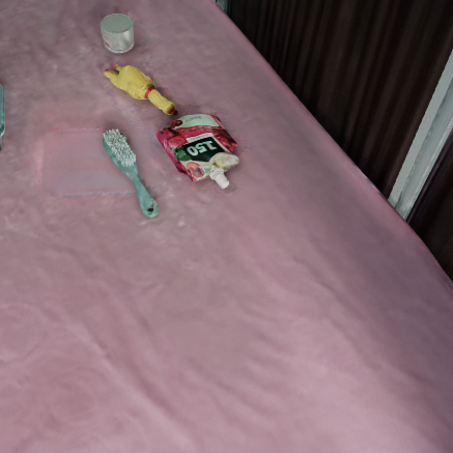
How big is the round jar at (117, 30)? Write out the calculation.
Real span ~ 6.0 cm
Edge pixels: (117, 13), (117, 49)
Apparent span = 49 - 13 = 36 px
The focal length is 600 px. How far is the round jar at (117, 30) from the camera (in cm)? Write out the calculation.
Distance = focal length * real span / apparent span = 600 * 6.0 / 36 = 100.0 cm
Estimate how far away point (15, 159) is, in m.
0.89
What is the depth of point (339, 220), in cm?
85.5
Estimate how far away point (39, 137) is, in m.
0.91
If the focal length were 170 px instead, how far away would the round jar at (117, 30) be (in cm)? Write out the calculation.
Distance = focal length * real span / apparent span = 170 * 6.0 / 36 = 28.3 cm
